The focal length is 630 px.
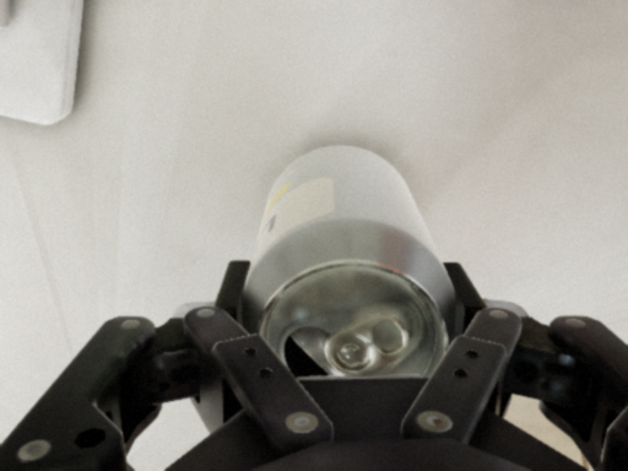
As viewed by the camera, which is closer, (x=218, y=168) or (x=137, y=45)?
(x=137, y=45)

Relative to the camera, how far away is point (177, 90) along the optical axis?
0.924 feet

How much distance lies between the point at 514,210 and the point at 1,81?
23.7 cm

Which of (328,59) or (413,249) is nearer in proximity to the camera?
(413,249)

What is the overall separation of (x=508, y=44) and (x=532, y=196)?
7.3 centimetres

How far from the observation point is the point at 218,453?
11.9 cm

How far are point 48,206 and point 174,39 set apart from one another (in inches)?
3.99

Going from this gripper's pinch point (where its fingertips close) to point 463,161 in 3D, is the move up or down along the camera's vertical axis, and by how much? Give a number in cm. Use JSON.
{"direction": "up", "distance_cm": 5.0}

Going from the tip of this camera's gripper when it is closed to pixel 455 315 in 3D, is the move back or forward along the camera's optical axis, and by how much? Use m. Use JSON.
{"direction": "back", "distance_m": 0.033}

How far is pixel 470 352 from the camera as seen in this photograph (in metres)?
0.14

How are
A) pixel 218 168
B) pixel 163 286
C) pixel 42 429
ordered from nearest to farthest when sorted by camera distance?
pixel 42 429 → pixel 218 168 → pixel 163 286

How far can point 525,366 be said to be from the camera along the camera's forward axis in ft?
0.54

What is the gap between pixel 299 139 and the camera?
29.0 cm

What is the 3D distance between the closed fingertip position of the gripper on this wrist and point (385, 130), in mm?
98

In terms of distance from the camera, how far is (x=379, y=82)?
281 millimetres

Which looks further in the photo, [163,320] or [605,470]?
[163,320]

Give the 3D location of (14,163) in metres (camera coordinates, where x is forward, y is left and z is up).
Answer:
(0.293, 0.140, 0.033)

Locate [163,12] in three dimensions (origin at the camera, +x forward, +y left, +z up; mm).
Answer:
(270, 64, 95)

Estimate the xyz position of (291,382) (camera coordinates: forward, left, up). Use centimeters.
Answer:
(13.0, 0.5, -3.0)

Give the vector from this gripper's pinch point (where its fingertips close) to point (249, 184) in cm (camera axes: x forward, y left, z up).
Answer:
(7.9, 4.1, 4.0)

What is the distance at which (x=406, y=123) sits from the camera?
288mm

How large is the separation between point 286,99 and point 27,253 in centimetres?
14.9

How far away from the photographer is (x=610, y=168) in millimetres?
296

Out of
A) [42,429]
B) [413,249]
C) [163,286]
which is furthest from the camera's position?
[163,286]

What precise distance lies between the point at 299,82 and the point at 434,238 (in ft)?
0.33

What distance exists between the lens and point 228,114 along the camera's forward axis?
286 millimetres

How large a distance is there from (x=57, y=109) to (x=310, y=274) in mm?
163
